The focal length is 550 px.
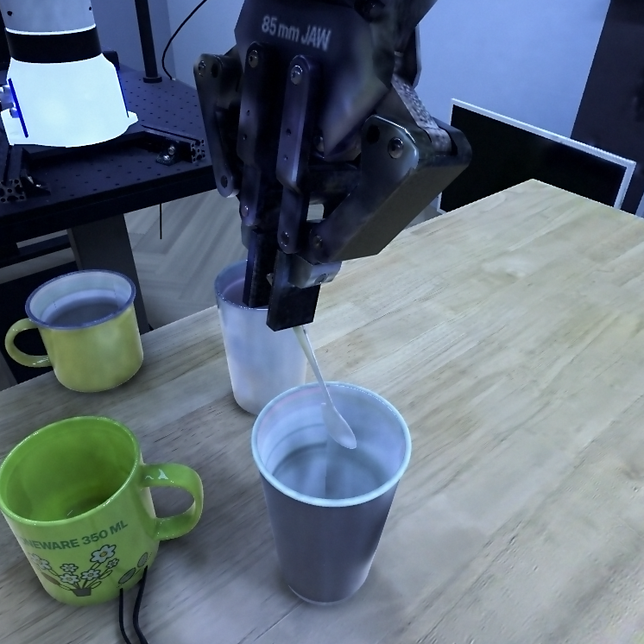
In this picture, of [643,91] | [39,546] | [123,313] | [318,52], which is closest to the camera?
[318,52]

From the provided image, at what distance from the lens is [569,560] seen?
0.40 metres

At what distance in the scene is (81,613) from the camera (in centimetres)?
36.4

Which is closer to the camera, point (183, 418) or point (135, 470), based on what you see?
point (135, 470)

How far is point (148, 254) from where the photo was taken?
2078 millimetres

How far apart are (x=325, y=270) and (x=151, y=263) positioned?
1.93 m

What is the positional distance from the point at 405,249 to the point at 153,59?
743mm

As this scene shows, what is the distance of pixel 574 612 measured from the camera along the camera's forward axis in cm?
37.4

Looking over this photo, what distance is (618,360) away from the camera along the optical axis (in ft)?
1.94

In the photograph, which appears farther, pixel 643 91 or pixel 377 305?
pixel 643 91

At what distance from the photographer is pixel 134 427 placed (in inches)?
19.50

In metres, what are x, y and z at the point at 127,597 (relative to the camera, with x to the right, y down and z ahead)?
(-0.132, 0.188, 0.373)

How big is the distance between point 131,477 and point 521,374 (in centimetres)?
40.0

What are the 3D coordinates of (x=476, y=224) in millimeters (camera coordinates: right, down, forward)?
(237, -151, 845)

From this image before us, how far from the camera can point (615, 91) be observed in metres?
1.71

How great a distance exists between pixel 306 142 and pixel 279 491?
0.19m

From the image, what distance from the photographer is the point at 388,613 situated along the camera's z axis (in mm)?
370

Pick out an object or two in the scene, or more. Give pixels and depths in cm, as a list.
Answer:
- gray cup (323, 487): 39.9 cm
- teaspoon (334, 424): 32.1 cm
- green cup (73, 491): 41.1 cm
- yellow cup (66, 317): 55.0 cm
